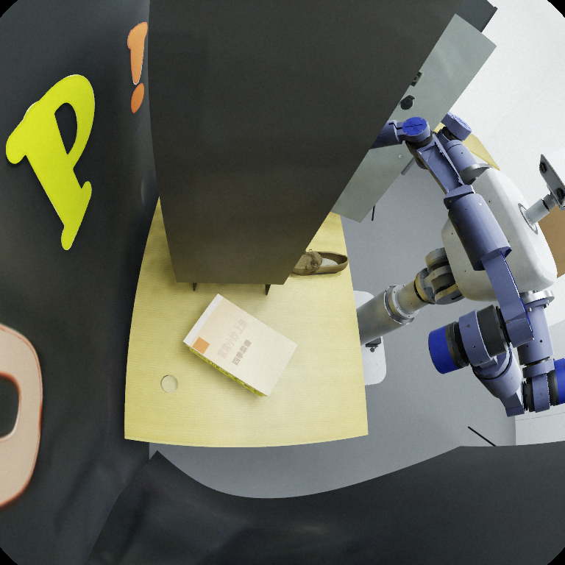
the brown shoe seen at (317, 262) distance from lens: 0.926 m
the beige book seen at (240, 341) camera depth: 0.702 m
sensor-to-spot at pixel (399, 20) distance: 0.171 m
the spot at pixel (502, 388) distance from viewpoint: 0.307 m
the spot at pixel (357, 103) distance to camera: 0.285 m
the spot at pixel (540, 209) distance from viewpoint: 0.394 m
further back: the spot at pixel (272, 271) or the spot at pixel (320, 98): the spot at pixel (272, 271)
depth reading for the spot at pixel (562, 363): 0.333 m
